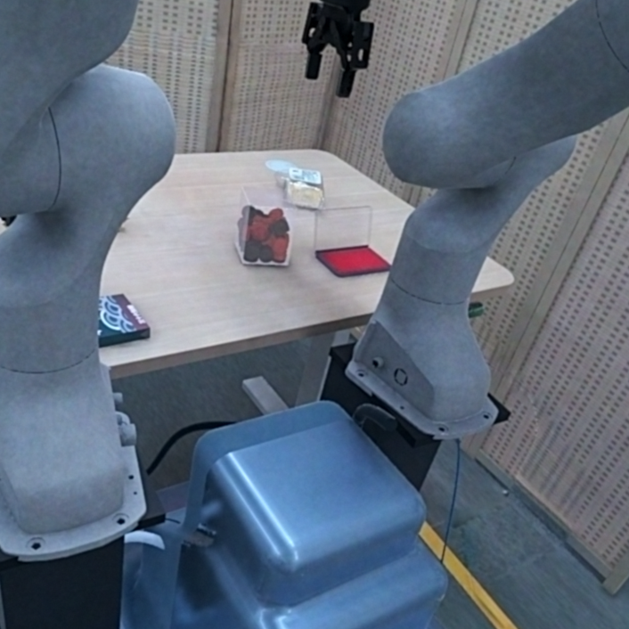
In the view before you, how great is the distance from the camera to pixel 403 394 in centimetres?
86.4

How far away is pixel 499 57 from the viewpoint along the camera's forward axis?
685 mm

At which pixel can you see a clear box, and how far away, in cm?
(263,207), 107.6 cm

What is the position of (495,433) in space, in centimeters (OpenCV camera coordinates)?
(51.0, 33.8, 184.9)

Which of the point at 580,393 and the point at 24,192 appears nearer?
the point at 24,192

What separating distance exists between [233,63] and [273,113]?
10.35 inches

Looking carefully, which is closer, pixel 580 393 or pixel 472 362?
pixel 472 362

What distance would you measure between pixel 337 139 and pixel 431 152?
1626 millimetres

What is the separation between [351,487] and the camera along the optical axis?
0.692 meters

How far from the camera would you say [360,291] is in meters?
1.127

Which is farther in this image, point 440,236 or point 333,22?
point 333,22

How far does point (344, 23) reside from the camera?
3.088 ft

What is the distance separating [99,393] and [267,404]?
4.232 ft

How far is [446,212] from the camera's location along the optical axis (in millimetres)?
814

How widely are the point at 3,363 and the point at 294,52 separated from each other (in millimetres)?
1680

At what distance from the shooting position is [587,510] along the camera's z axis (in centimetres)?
164.0

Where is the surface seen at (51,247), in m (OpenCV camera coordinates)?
(-0.223, -0.057, 0.540)

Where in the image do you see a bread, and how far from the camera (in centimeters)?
[306, 187], 136.8 centimeters

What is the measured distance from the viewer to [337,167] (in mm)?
1639
